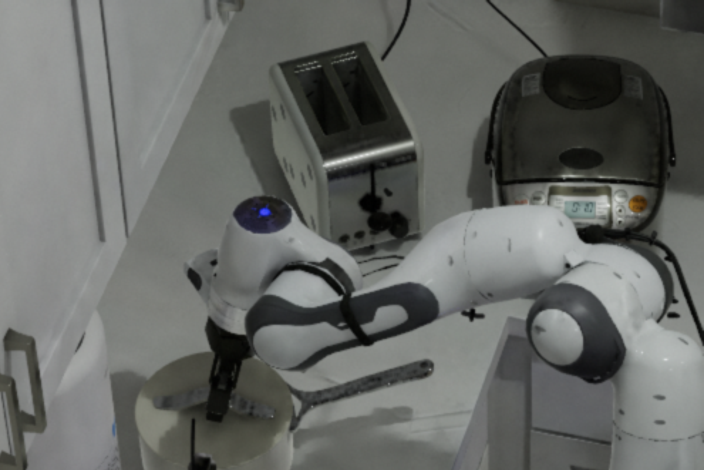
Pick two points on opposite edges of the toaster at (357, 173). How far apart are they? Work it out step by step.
Real size ~ 27.7 cm
Opposite edges: (315, 53), (382, 242)
Size in pixels = sqrt((382 - 315)**2 + (242 - 53)**2) = 201 px
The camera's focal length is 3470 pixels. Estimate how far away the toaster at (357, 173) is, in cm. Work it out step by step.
Distance = focal length * real size / size in pixels = 3470 * 27.7 / 201 = 478.2 cm
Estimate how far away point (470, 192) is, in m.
4.854
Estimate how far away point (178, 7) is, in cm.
412.7
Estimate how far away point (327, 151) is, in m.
4.651
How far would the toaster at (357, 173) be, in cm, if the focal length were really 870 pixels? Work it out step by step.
Distance = focal length * real size / size in pixels = 870 * 27.7 / 201 = 119.9 cm
